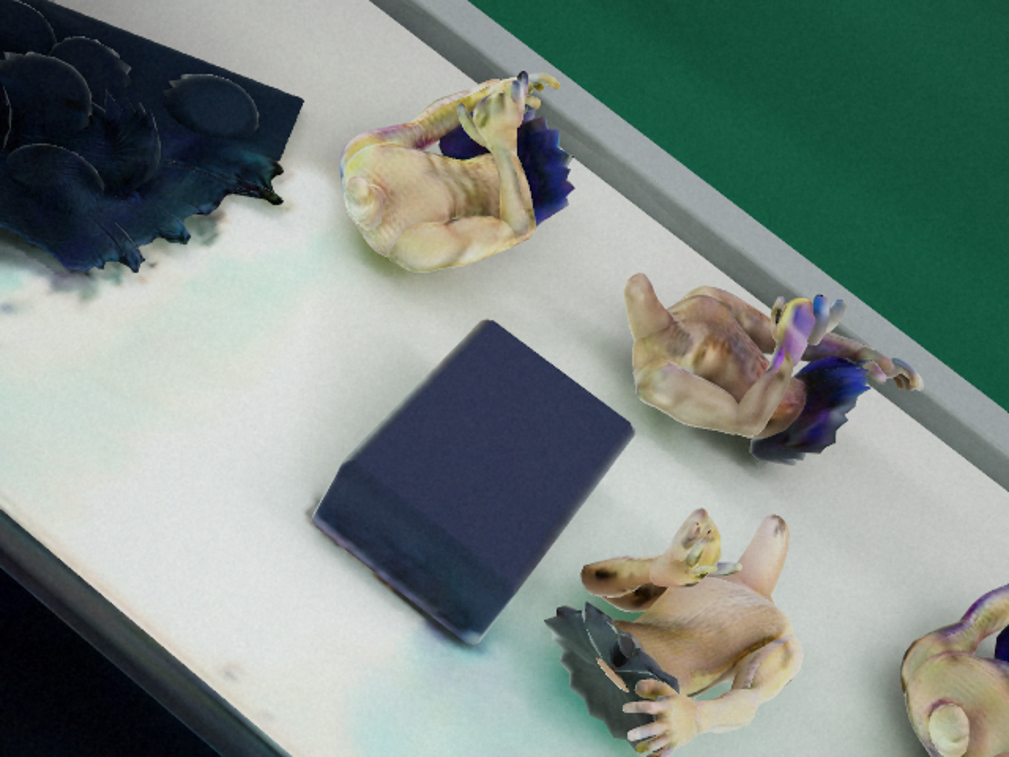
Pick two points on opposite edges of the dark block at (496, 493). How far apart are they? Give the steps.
True size ~ 7.4 cm
Edges: (389, 413), (557, 539)
Apparent size = sqrt((557 - 389)**2 + (539 - 413)**2) = 210 px
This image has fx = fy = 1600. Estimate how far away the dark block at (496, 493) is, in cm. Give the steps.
Distance from the camera = focal length * true size / apparent size = 1600 * 7.4 / 210 = 56.4 cm
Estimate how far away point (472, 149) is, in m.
0.706
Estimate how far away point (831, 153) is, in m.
0.885
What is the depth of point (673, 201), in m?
0.770
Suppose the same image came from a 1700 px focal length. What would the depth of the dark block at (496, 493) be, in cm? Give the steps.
Distance from the camera = focal length * true size / apparent size = 1700 * 7.4 / 210 = 59.9 cm
